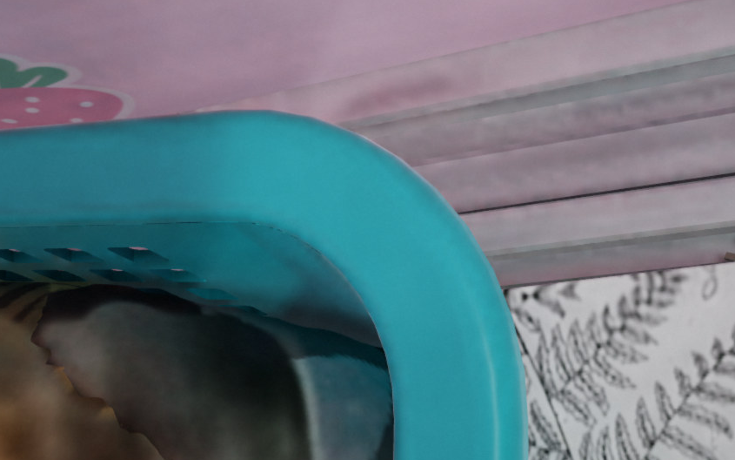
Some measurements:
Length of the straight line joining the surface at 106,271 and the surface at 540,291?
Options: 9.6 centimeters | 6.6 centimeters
9.6 centimeters
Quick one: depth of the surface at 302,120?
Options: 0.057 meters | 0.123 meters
0.123 meters
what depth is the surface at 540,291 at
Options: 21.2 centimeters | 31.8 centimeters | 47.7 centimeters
21.2 centimeters
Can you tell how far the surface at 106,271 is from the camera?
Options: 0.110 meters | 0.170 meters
0.170 meters
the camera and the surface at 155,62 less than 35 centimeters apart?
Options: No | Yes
Yes
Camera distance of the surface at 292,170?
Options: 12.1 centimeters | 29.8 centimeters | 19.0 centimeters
12.1 centimeters
